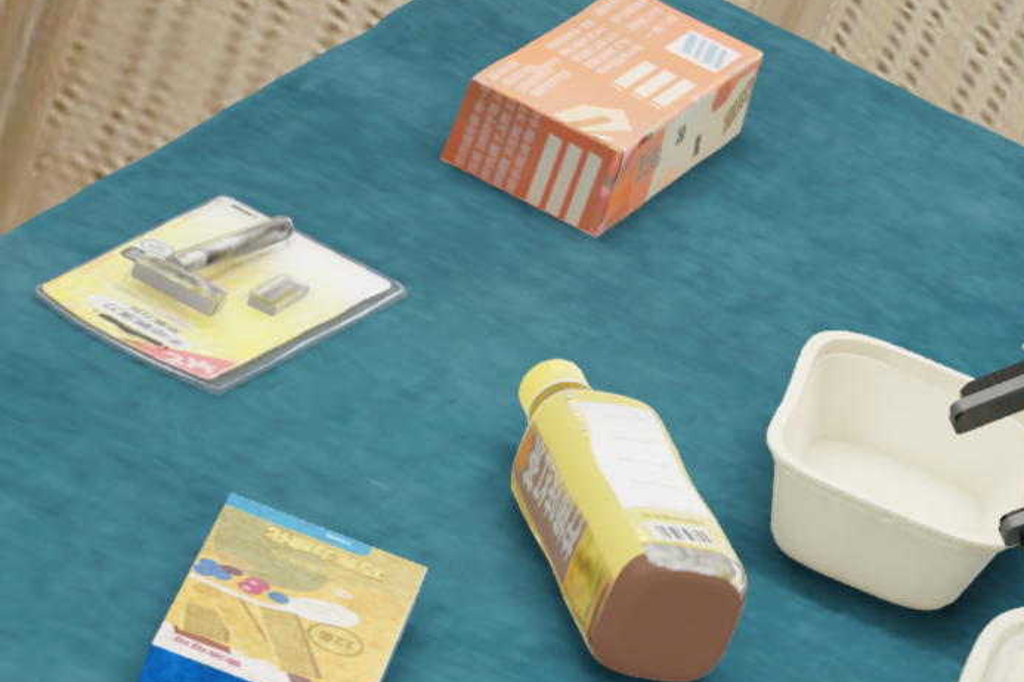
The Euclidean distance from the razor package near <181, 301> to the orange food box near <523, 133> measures 1.0 feet.
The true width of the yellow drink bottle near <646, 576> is 0.2 feet.
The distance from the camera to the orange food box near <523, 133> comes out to 8.2 feet.
